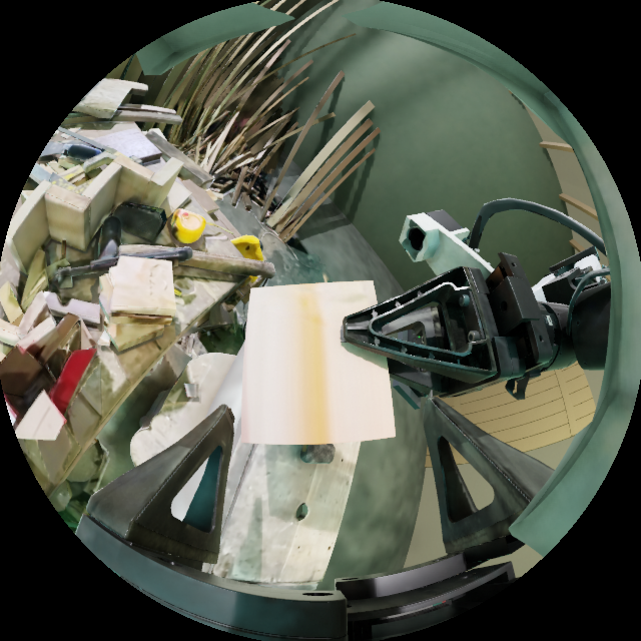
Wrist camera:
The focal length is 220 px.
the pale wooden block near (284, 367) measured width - 7.2 cm
